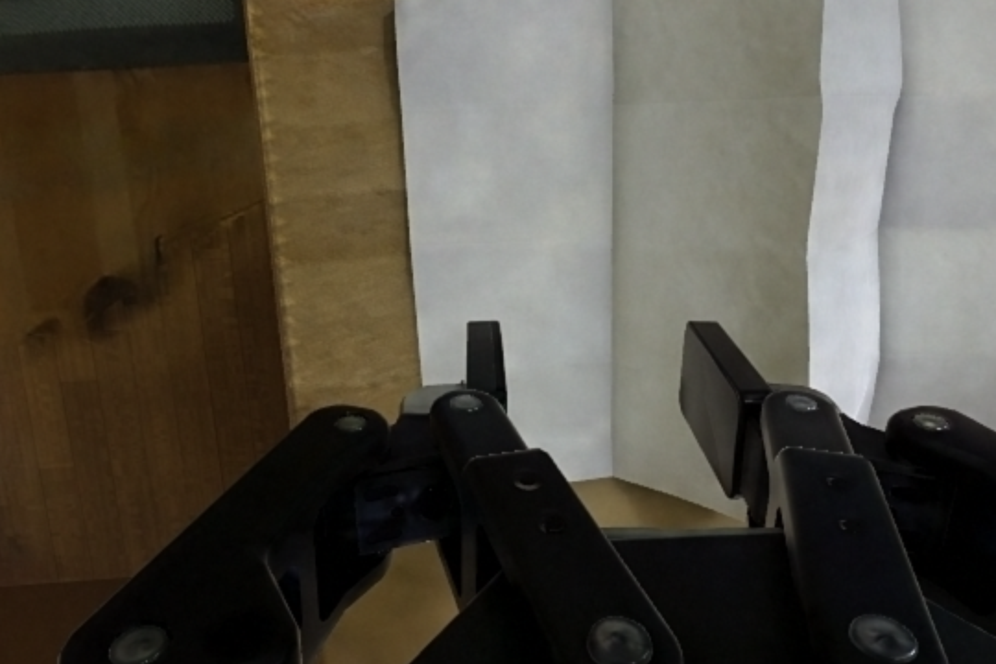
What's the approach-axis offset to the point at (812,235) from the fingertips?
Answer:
It's 51 mm.
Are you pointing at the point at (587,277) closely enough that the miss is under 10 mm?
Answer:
No
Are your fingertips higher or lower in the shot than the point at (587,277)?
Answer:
In the shot, the fingertips appear lower than the point at (587,277).
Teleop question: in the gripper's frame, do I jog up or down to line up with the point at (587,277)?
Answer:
It's down.
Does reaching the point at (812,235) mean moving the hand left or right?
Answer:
Right for the point at (812,235).
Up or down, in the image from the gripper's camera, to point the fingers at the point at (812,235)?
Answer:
Up in the wrist-cam view.
